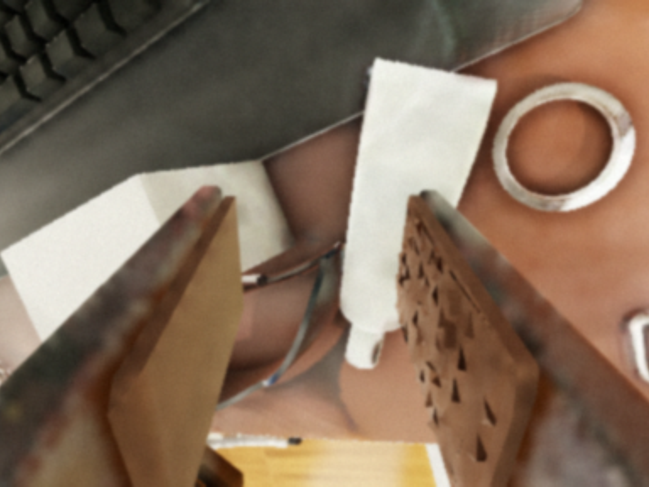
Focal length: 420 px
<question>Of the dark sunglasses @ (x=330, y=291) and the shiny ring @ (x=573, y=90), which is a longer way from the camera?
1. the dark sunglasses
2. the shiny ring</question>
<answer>1. the dark sunglasses</answer>
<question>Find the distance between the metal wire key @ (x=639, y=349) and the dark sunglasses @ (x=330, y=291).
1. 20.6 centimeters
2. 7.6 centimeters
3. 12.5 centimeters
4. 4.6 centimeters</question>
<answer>3. 12.5 centimeters</answer>
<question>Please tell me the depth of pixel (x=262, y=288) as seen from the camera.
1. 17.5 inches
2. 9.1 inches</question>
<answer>2. 9.1 inches</answer>
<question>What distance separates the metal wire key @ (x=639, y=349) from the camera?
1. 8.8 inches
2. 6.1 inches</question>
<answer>2. 6.1 inches</answer>
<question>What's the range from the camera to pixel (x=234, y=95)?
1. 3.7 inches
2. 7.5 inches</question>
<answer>2. 7.5 inches</answer>
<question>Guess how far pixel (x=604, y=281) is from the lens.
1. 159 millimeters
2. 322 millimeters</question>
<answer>1. 159 millimeters</answer>
